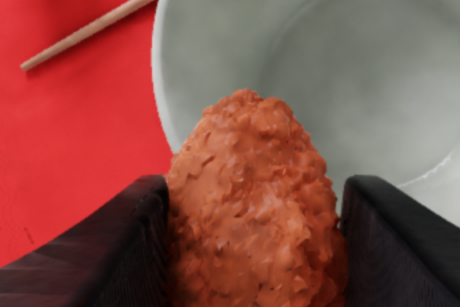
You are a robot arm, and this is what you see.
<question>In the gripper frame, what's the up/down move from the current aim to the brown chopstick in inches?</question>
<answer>0.4 inches up</answer>
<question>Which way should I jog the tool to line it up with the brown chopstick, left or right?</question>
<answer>left</answer>
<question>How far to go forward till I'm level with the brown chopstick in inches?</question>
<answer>approximately 9.5 inches</answer>
